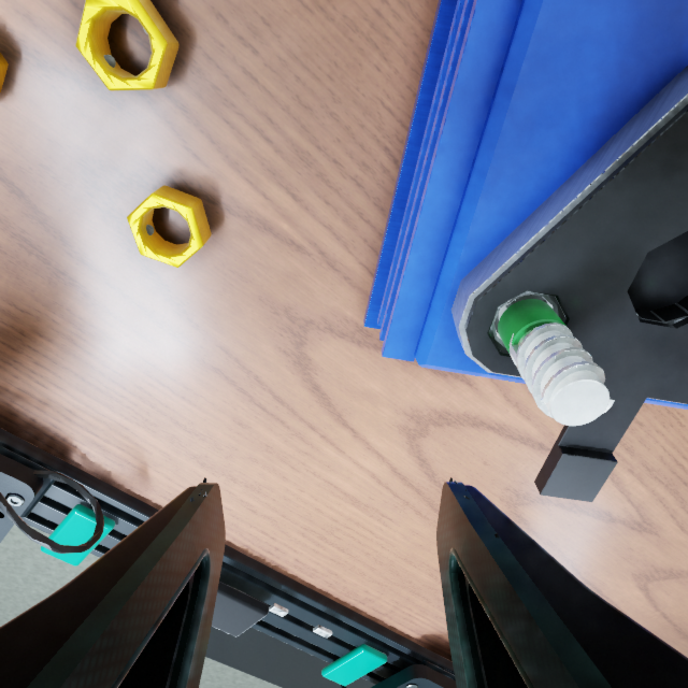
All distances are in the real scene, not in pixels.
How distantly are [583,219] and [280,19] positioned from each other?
5.41 inches

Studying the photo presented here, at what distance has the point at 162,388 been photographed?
10.89 inches

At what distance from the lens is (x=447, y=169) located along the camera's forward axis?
167 mm

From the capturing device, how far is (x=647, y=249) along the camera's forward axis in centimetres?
15.7

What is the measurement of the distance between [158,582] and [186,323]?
20.5cm

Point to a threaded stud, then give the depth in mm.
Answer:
(560, 389), 131 mm

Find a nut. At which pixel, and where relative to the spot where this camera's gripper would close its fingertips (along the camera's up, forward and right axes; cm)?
(96,15), offset (15.0, 8.1, -8.7)

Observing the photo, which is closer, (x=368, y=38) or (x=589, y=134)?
(x=589, y=134)

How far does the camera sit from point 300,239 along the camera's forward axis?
0.23 metres

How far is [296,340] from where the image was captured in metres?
0.26

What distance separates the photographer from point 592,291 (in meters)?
0.17

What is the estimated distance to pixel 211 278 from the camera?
243mm

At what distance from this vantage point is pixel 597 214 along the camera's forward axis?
0.15m

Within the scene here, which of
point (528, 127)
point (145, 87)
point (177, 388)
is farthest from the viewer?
point (177, 388)

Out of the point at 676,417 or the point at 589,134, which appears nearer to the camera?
the point at 589,134

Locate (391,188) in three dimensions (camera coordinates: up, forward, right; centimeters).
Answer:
(7.1, 22.1, 2.2)

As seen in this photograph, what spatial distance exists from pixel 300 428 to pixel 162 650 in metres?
0.22

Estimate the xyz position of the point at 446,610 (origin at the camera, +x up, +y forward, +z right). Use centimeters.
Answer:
(-4.8, 8.7, 1.8)

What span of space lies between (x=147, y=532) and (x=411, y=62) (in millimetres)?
196
